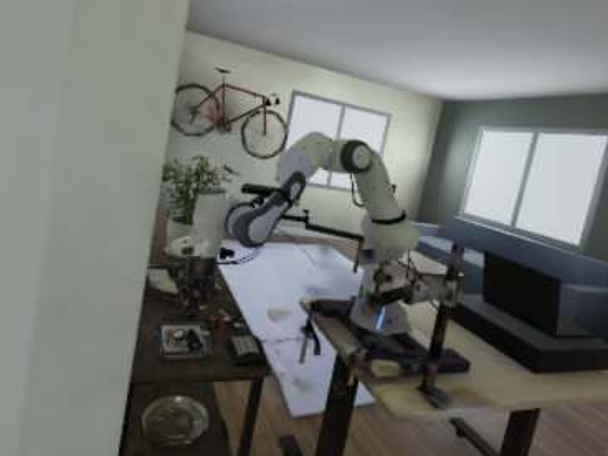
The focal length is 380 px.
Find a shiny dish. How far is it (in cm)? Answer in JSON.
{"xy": [171, 417], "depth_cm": 121.7}
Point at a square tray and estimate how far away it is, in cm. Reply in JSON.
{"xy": [161, 332], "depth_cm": 103.6}
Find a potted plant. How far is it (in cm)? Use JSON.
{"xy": [184, 227], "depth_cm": 167.6}
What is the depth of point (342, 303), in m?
1.544
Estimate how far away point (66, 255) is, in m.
0.488
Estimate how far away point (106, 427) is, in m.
0.541
